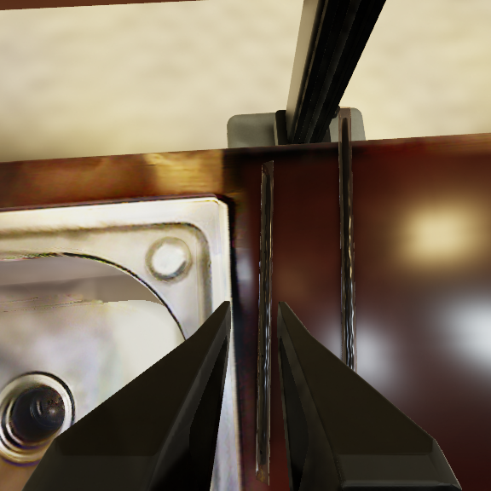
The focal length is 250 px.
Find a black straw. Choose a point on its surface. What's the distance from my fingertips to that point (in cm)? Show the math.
Where the fingertips would meet: at (254, 312), depth ≈ 11.8 cm
Black straw: at (265, 225), depth ≈ 18.7 cm
Ahead = object depth - fingertip depth = 18.7 - 11.8 = 6.9 cm
Right of the fingertips ≈ 0.6 cm
Down from the fingertips ≈ -4.5 cm
Total distance = √(ahead² + right² + down²) = √(6.9² + 0.6² + (-4.5)²) = 8.3 cm
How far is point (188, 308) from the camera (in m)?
0.187
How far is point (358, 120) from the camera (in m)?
0.853
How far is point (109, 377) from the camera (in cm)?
34.4
